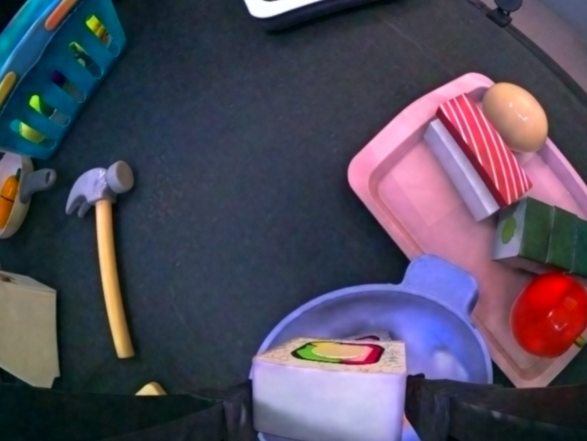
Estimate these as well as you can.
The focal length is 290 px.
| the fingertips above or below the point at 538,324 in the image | below |
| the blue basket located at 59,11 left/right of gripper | left |
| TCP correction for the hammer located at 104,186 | 7 inches left, then 3 inches up |
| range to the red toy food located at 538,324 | 5 inches |
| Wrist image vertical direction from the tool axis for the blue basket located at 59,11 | up |
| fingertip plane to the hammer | 4 inches |
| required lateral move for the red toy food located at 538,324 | right |
